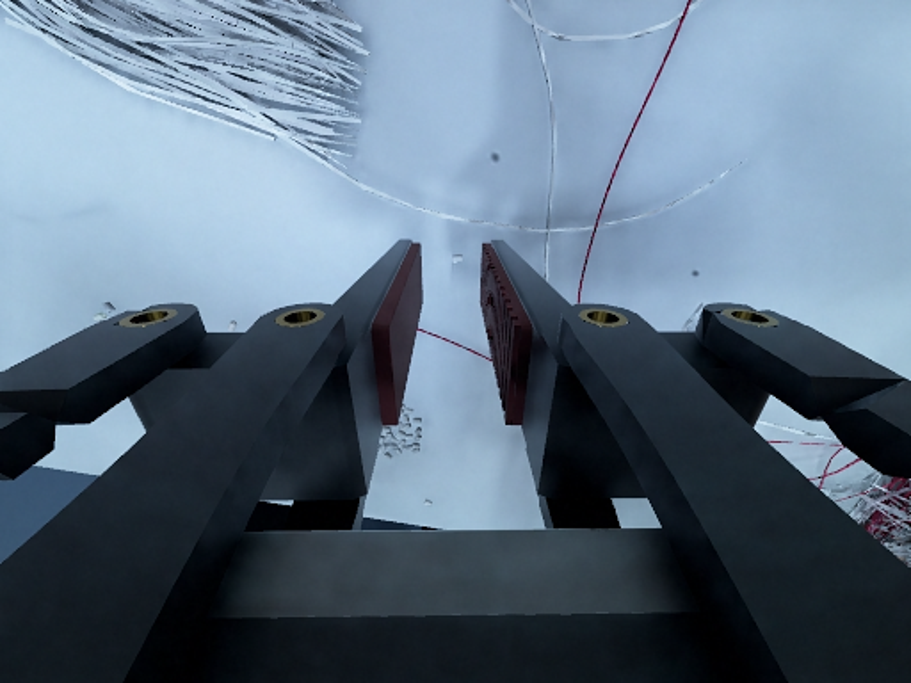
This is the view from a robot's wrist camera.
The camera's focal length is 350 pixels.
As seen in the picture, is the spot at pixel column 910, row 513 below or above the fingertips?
below

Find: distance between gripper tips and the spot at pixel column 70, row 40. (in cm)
13.9

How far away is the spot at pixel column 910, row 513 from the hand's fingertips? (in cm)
30.0

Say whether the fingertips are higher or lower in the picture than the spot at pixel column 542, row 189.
lower

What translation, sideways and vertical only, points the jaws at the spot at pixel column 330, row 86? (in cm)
left by 4.0 and up by 5.7

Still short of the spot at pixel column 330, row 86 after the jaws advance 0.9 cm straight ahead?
yep

